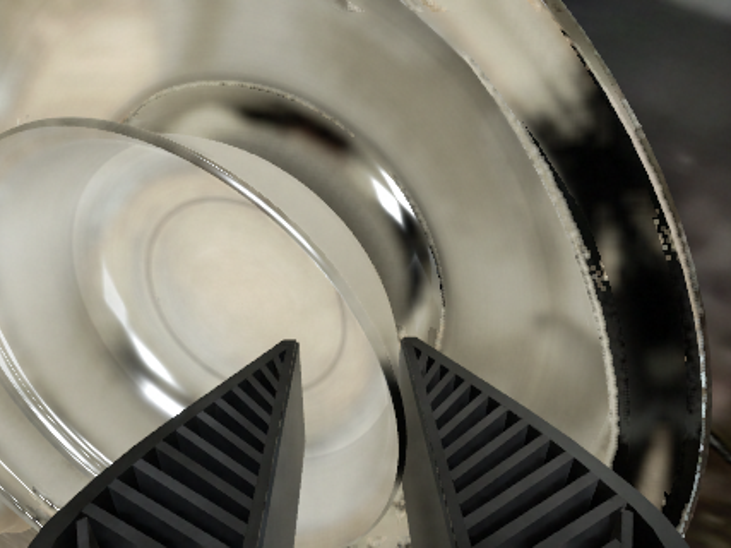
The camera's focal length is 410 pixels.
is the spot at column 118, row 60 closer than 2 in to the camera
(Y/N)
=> N
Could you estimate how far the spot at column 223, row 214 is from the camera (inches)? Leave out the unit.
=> 4.2
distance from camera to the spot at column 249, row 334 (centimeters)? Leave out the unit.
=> 12.4
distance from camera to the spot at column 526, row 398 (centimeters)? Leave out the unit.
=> 9.5
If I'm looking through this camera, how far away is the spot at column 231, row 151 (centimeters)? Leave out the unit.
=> 7.6
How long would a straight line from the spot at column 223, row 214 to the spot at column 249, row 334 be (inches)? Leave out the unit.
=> 1.5
